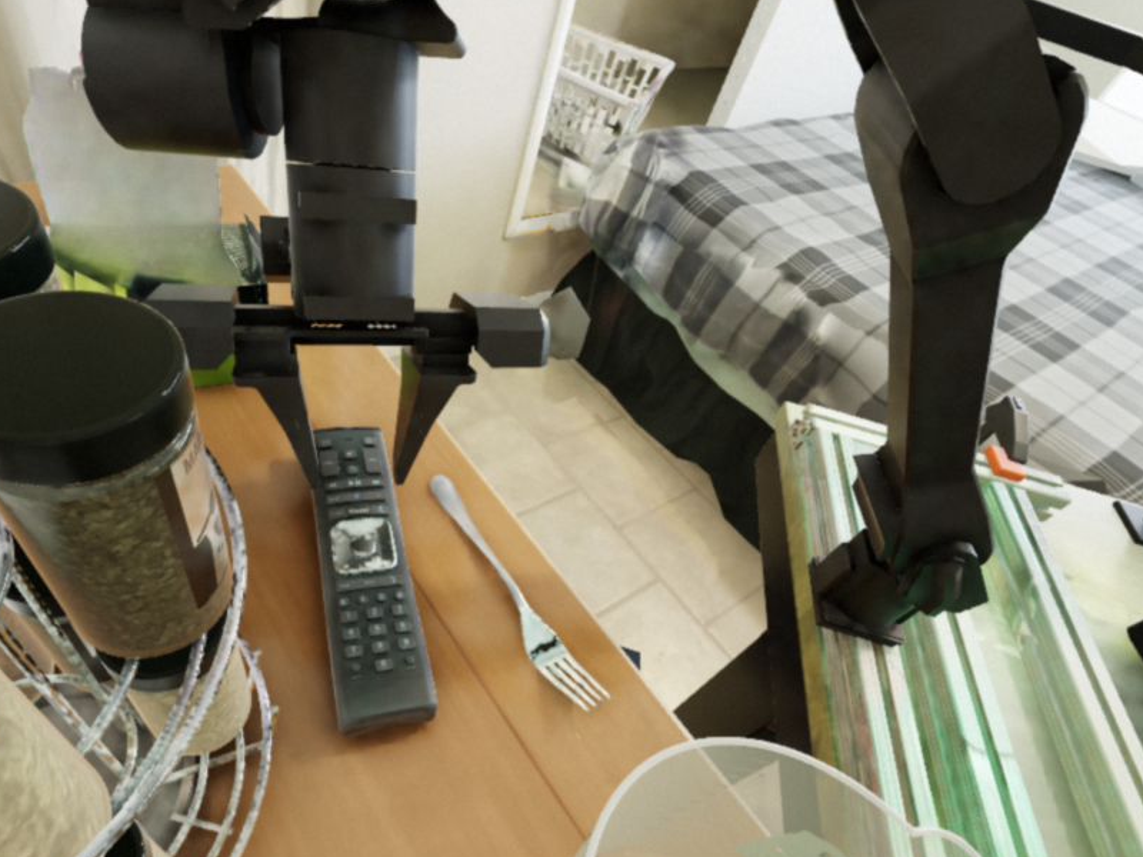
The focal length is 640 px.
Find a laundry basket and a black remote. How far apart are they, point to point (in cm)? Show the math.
Laundry basket: at (592, 124), depth ≈ 195.0 cm
Black remote: at (376, 637), depth ≈ 32.0 cm
Offset in the image plane ≈ 124.8 cm
Depth offset = 195.0 - 32.0 = 163.0 cm
Total distance = √(offset in the image plane² + depth offset²) = √(124.8² + 163.0²) = 205.3 cm
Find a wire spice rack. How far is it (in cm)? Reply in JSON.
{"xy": [159, 804], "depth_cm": 27.3}
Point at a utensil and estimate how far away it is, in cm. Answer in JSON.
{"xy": [533, 637], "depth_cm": 36.3}
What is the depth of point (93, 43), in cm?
24.8
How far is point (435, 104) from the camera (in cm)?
138.1
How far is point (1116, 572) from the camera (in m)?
0.656
